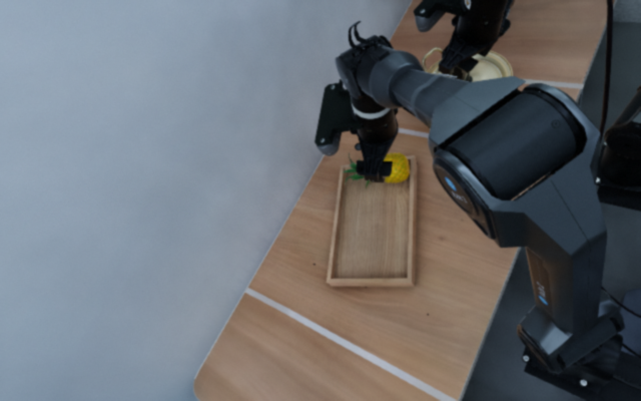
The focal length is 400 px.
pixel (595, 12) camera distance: 31.7 inches
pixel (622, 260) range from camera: 48.3 inches
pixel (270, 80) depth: 28.1 inches
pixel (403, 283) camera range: 27.1 inches
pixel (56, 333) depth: 20.9 inches
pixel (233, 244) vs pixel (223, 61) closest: pixel (223, 61)
